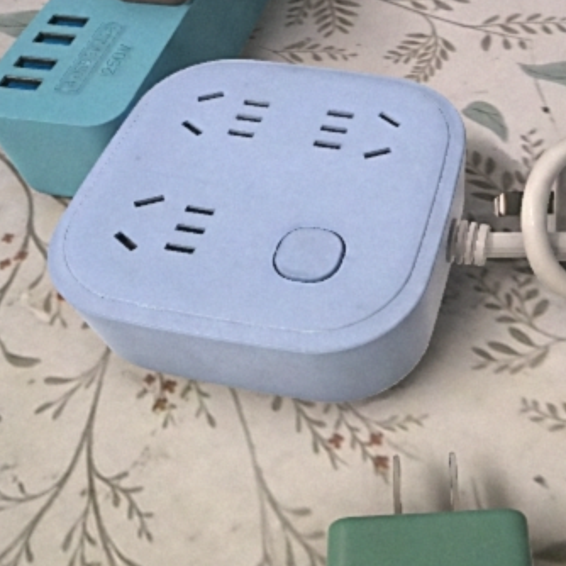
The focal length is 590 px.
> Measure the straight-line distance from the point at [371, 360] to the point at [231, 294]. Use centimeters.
roughly 3.6 cm
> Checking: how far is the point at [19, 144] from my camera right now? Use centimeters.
roughly 21.2 cm
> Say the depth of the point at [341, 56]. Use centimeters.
roughly 25.0 cm
